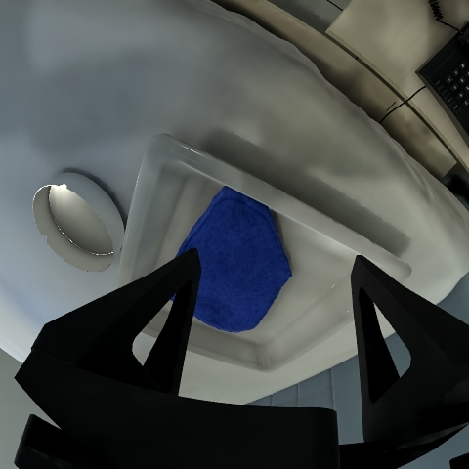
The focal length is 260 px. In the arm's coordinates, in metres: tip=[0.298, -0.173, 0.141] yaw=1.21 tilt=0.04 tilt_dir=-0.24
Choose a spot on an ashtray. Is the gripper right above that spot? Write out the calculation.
Ashtray: pixel (73, 228)
Going straight down, the gripper lands at: (280, 166)
Gap right in the picture ≈ -0.239 m
Gap up in the picture ≈ -0.068 m
Picture right, in the arm's axes = (cos(yaw), sin(yaw)) = (cos(1.21), sin(1.21)) = (0.353, 0.936)
Picture up, in the arm's axes = (-sin(yaw), cos(yaw)) = (-0.936, 0.353)
Move = gap right * picture right + gap up * picture up = -0.239 * (0.353, 0.936) + (-0.068) * (-0.936, 0.353) = (-0.021, -0.248) m
Goal = tip + move = (0.298, -0.173) + (-0.021, -0.248) = (0.277, -0.421) m
Distance to move = sqrt((-0.021)^2 + (-0.248)^2) = 0.249 m
Lined up (within 0.02 m)? 0.249 >= 0.02, so no
